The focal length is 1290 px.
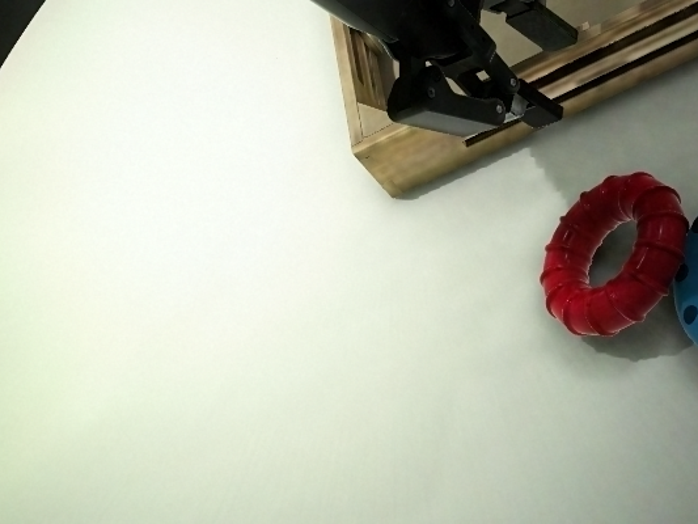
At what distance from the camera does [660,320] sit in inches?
27.66

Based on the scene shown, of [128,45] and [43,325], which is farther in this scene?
[128,45]

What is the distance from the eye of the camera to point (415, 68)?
2.085 ft

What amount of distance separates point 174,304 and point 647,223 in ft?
1.193

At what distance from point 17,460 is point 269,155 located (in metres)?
0.280

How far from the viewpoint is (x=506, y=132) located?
31.92 inches

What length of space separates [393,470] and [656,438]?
6.08 inches

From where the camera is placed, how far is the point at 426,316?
0.785m

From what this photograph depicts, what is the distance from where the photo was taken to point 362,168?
2.876ft

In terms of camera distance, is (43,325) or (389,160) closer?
(389,160)

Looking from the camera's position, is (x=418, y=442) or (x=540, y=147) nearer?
(x=418, y=442)

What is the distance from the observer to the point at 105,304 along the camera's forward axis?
3.085 ft

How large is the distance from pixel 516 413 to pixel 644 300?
0.102 metres

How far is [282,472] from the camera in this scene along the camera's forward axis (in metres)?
0.781

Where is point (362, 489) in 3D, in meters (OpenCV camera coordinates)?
(0.008, 0.131, 0.746)

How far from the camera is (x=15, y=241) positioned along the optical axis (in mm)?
1034

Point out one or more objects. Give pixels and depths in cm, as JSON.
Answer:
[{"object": "red ring", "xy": [587, 233], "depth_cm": 72.4}]

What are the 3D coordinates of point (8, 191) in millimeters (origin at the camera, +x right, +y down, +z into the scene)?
(-284, -59, 1073)
